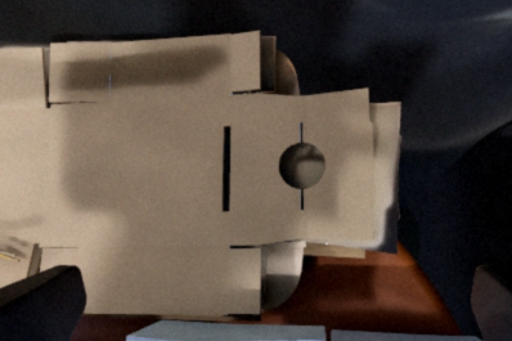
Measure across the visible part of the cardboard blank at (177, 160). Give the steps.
Physical size ~ 13.3 cm
Endpoints: (177, 37), (177, 314)
Size in pixels = 314 - 37 = 277 px
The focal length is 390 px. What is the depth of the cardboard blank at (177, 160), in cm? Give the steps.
Depth = focal length * physical size / size in pixels = 390 * 13.3 / 277 = 18.7 cm
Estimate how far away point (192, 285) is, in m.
0.176
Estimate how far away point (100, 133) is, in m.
0.193
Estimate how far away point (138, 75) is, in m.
0.194
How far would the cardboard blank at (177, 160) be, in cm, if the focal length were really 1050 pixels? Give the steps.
Depth = focal length * physical size / size in pixels = 1050 * 13.3 / 277 = 50.4 cm
